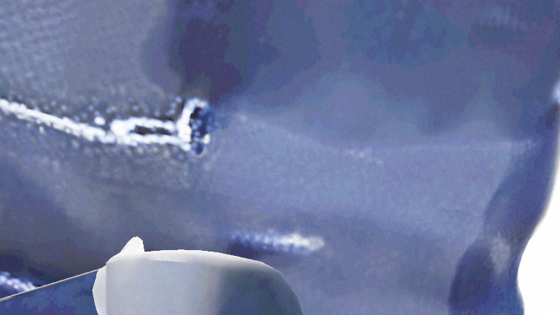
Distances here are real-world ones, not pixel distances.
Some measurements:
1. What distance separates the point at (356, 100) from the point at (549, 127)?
Approx. 9.9 cm
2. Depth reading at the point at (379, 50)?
Approx. 31.3 cm
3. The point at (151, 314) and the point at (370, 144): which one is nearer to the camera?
The point at (151, 314)
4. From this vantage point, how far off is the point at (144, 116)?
Approx. 31.2 cm
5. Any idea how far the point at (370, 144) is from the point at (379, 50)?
Approx. 4.6 cm
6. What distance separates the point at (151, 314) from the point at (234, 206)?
Approx. 19.6 cm
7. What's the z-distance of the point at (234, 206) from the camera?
Approx. 31.6 cm
